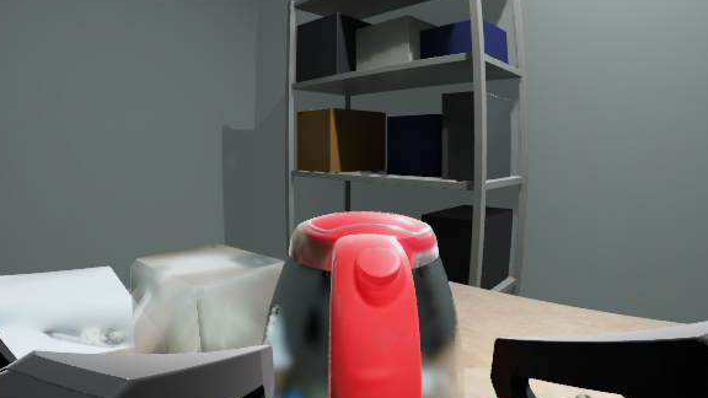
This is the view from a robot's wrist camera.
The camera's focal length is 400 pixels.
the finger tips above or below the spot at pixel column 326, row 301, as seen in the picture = below
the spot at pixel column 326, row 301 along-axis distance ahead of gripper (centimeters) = 10.0
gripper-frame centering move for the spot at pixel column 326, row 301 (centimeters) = 2.1 left, 1.4 down
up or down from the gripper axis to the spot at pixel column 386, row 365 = down
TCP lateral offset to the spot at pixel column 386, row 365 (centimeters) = 0.3 right
